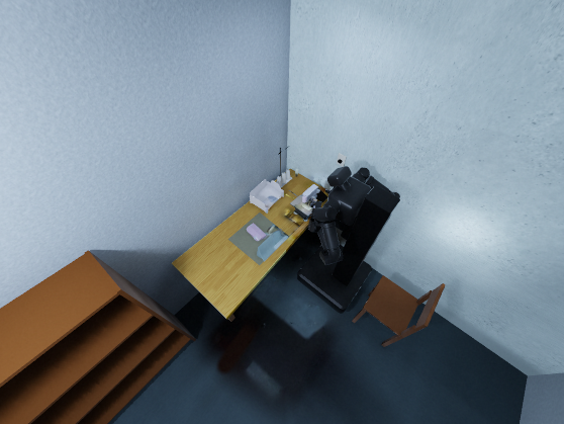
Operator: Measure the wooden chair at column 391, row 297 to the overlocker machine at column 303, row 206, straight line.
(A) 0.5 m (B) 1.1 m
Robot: (B)
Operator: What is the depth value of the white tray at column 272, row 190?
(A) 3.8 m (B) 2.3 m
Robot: (B)
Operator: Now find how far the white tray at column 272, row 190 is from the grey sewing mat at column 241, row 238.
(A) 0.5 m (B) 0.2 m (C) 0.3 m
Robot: (A)
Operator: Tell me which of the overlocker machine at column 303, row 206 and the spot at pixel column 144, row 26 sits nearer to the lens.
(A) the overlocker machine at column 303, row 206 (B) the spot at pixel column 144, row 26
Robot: (B)
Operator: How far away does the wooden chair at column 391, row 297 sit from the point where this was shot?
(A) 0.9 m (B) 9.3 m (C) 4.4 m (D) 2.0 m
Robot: (D)
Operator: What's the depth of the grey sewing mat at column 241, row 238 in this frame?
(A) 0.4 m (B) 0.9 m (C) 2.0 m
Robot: (C)
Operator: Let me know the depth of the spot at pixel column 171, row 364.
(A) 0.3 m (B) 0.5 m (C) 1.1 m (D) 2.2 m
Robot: (D)
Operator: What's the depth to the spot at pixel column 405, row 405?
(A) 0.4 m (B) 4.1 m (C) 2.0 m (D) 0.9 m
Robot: (C)
